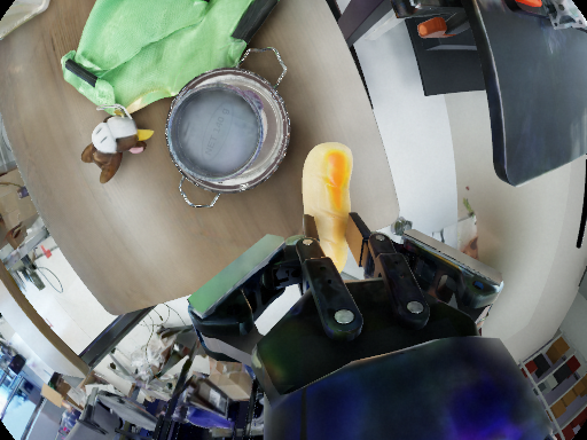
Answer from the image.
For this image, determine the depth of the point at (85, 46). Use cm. 13.7 centimetres
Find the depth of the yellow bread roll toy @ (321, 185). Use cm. 15.0 centimetres
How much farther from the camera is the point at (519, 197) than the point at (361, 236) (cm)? 86.3 centimetres
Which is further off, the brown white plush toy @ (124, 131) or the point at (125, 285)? the point at (125, 285)
